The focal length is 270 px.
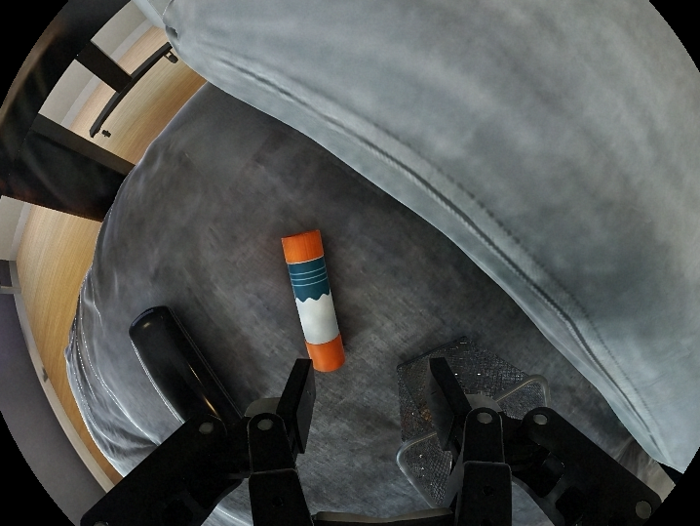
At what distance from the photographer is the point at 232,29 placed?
0.271ft

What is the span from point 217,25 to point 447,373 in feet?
0.622

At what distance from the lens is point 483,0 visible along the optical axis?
4.0 cm

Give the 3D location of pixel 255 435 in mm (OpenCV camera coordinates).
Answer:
(-27, 48, 61)

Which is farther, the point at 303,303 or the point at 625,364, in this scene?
the point at 303,303

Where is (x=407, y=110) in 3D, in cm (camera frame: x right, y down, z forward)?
(1.8, -5.0, 7.7)

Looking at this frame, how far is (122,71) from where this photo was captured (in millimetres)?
677

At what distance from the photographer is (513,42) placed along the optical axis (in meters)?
0.043

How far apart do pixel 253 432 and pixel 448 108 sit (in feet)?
0.362

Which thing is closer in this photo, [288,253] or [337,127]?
[337,127]

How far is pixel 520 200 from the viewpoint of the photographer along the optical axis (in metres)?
0.072

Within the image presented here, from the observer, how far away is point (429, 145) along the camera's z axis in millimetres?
82

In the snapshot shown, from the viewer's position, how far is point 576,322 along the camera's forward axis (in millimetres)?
86

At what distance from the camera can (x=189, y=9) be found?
79 millimetres

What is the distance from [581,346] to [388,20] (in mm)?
158

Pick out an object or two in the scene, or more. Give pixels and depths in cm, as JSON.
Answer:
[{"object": "glue stick", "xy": [304, 275], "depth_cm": 17.6}, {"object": "black glasses case", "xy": [194, 376], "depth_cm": 18.7}, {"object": "mesh stationery holder", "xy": [418, 436], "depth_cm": 11.8}]

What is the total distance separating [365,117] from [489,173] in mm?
49

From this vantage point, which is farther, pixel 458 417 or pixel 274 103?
pixel 274 103
